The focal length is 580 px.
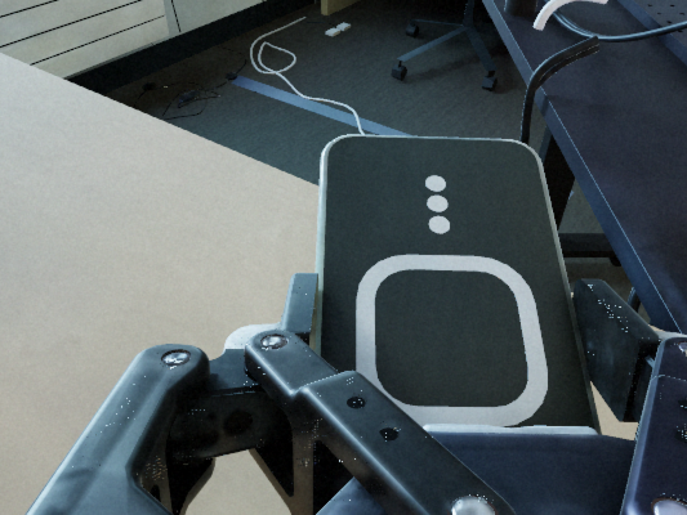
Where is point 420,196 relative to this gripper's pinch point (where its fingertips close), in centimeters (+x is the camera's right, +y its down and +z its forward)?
(-0.4, -3.0, 0.9)

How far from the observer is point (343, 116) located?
80.31 inches

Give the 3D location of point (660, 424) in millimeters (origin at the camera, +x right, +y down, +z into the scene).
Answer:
(49, 26, 88)

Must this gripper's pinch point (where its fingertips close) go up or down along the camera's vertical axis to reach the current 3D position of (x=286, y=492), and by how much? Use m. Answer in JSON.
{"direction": "down", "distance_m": 0.034}

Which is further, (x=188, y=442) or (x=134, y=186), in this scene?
(x=134, y=186)

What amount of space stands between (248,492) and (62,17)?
6.242 ft

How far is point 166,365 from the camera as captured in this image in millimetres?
110

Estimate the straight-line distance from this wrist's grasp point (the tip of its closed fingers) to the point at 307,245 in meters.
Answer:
0.163

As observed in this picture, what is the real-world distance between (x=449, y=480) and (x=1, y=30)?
1.928m

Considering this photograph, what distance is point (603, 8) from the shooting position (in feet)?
2.148

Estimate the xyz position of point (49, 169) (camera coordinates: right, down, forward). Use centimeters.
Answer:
(-18.7, -5.6, 37.6)

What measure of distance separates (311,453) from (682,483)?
54 millimetres

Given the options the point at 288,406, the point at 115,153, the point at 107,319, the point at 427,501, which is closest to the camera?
the point at 427,501

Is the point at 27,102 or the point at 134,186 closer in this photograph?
the point at 134,186

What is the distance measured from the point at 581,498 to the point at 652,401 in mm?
23

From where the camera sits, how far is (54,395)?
0.249 m

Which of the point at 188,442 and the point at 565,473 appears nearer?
the point at 565,473

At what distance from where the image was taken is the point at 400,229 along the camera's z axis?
17.3cm

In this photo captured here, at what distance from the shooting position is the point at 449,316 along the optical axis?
15.8 cm

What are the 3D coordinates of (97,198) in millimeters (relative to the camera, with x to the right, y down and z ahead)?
(-148, -35, 354)

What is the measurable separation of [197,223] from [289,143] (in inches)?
62.98

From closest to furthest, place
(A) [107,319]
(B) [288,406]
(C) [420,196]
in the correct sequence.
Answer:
(B) [288,406] < (C) [420,196] < (A) [107,319]

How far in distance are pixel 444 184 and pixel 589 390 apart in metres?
0.074

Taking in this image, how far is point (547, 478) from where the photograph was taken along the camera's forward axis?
3.40 inches

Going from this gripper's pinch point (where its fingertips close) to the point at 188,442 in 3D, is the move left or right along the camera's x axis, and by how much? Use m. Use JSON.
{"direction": "left", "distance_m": 0.058}

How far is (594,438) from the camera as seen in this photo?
0.095 meters

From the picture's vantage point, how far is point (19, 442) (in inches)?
9.17
